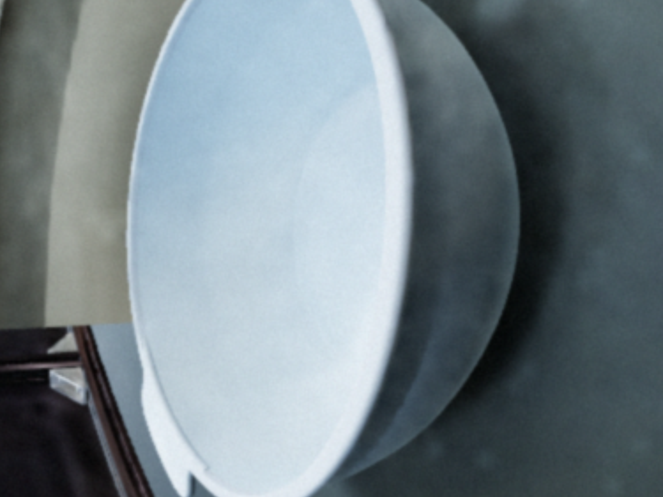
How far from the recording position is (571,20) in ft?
0.307

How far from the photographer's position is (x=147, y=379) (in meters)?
0.139

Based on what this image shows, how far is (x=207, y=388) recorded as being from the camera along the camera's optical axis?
143mm

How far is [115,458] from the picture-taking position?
0.331 meters

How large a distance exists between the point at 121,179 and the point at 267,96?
0.059 metres

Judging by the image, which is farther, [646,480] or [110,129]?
[110,129]

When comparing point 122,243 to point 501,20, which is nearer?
point 501,20

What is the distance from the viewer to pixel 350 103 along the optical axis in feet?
0.483

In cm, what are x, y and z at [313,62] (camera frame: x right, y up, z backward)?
(-0.5, 5.3, -14.4)

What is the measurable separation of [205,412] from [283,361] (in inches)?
1.19

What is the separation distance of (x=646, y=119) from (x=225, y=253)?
0.129 metres

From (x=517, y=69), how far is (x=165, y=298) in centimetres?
11.8

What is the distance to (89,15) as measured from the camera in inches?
5.47

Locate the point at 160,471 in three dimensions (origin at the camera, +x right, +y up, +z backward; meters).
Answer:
(-0.110, -0.140, -0.299)

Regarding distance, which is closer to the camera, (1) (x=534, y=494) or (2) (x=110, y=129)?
(1) (x=534, y=494)

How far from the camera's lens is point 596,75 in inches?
3.55

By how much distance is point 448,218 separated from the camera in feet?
0.218
